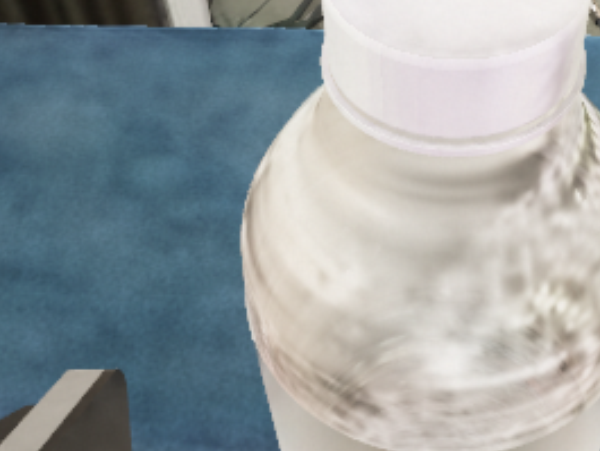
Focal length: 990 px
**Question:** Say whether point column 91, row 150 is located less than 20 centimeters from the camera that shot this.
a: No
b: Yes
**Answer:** a

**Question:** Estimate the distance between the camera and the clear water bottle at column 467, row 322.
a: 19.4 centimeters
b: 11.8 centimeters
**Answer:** b

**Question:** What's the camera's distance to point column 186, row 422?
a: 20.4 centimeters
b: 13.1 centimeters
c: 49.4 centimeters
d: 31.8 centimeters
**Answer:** d

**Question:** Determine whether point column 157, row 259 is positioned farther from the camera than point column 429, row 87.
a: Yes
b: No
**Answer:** a

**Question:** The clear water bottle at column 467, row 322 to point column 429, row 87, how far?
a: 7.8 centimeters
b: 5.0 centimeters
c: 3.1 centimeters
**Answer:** c

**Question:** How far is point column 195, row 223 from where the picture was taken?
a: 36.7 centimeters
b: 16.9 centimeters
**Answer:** a

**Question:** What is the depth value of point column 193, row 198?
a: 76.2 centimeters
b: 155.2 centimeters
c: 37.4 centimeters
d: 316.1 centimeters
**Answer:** c

